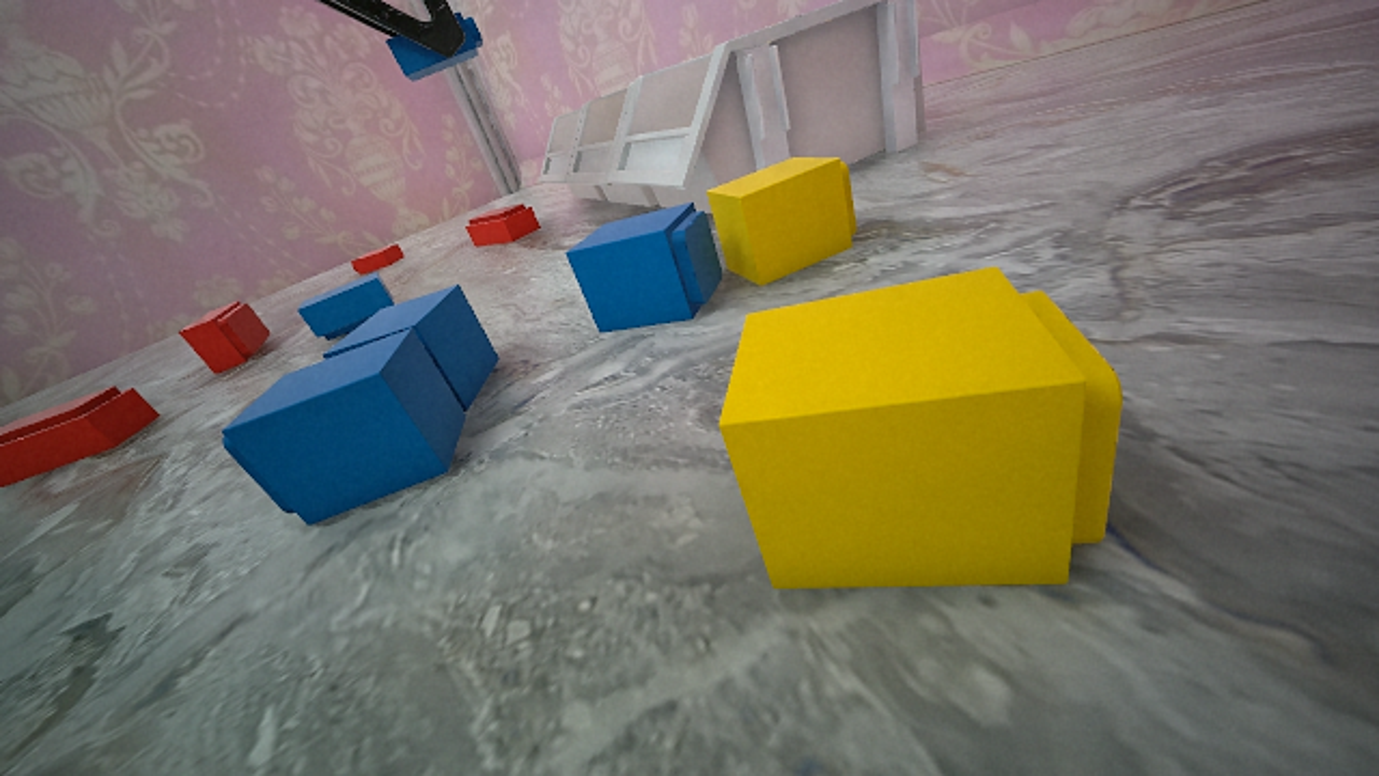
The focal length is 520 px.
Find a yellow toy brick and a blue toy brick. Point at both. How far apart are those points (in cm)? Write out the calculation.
Yellow toy brick: pixel (776, 220), depth ≈ 17.9 cm
Blue toy brick: pixel (677, 255), depth ≈ 17.0 cm
Gap across the image ≈ 3.7 cm
Depth gap = 17.9 - 17.0 = 0.9 cm
Total distance = √(gap across the image² + depth gap²) = √(3.7² + 0.9²) = 3.8 cm
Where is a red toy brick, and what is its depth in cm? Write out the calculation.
Location: (78, 430)
Edges: (62, 403), (82, 458)
Apparent size = √((82 - 62)² + (458 - 403)²) = 59 px
True size ≈ 3.1 cm
Distance from the camera = focal length × true size / apparent size = 520 × 3.1 / 59 = 27.3 cm
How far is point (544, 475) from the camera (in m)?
0.127
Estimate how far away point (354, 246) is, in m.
0.803
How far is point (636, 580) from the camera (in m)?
0.090
